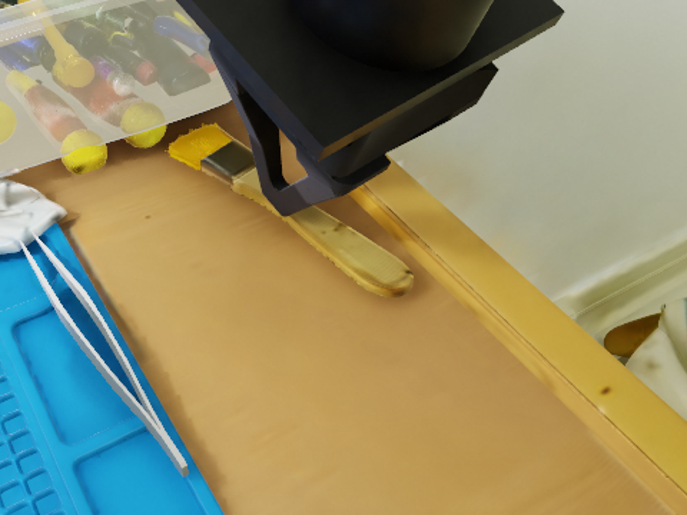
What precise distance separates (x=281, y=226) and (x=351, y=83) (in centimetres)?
10.8

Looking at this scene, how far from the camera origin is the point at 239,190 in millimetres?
319

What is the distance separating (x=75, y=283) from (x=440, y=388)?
12.8 centimetres

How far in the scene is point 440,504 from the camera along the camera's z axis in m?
0.23

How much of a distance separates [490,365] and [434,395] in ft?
0.08

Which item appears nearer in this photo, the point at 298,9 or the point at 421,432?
the point at 298,9

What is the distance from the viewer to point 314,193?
257 mm

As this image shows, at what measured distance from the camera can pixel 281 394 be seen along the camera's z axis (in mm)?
252

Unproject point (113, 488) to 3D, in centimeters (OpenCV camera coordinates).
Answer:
(-6.6, 6.6, 22.4)

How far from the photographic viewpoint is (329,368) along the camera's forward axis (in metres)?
0.26

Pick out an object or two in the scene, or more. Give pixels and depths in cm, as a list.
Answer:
- off-white cloth [2, 205]: 29.6 cm
- metal tweezers [175, 457]: 22.3 cm
- wooden brush [372, 266]: 28.6 cm

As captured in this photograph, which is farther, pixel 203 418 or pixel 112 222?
pixel 112 222

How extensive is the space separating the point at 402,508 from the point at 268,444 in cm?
4.4

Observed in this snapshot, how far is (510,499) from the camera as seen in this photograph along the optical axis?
0.750 ft

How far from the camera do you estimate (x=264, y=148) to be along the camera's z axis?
27.9 centimetres

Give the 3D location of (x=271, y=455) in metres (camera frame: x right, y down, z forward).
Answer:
(-0.022, 0.059, 0.236)

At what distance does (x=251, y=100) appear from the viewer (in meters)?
0.26

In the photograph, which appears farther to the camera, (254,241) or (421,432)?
(254,241)
